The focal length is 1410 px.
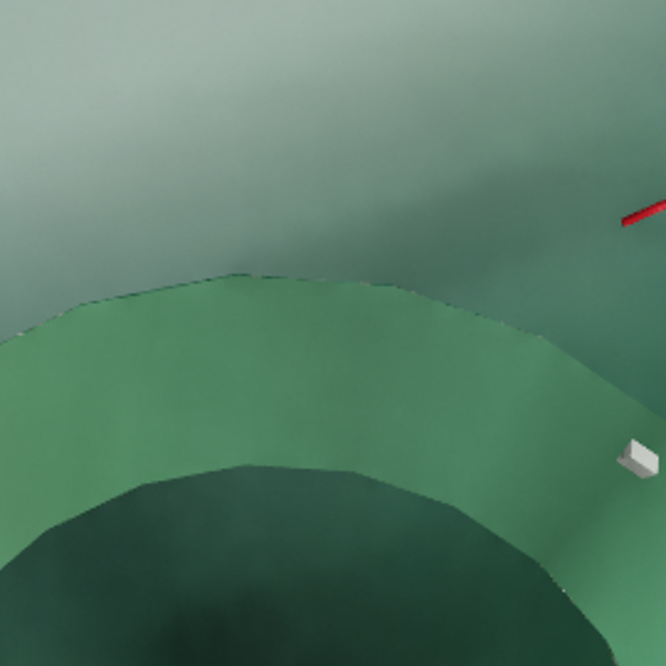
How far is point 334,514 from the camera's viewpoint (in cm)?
18.0

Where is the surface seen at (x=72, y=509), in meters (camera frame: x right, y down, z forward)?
(-0.015, 0.010, 0.079)

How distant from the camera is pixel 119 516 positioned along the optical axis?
0.579 ft

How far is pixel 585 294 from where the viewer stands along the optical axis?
0.179 metres

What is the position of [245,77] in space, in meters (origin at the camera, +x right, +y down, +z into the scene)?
(-0.011, -0.031, 0.170)

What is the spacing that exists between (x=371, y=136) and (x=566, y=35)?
0.086 ft

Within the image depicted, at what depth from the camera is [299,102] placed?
0.171 metres

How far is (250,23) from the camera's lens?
16.9 centimetres

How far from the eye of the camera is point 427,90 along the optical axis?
0.567ft

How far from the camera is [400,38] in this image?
172 millimetres

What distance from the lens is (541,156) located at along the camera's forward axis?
17.6 centimetres

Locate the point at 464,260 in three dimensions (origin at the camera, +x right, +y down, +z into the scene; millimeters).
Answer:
(16, -9, 177)

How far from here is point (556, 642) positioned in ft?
0.610
